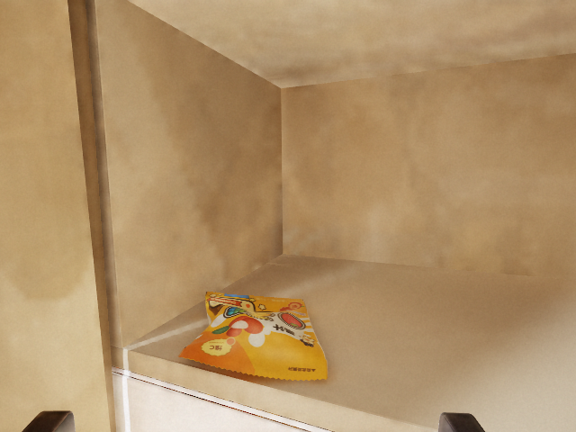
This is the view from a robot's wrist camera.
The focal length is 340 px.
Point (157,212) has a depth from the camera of 0.255 m.
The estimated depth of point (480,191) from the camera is 0.395 m.
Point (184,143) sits 0.282 m from the camera.
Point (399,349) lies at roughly 0.229 m from the camera.
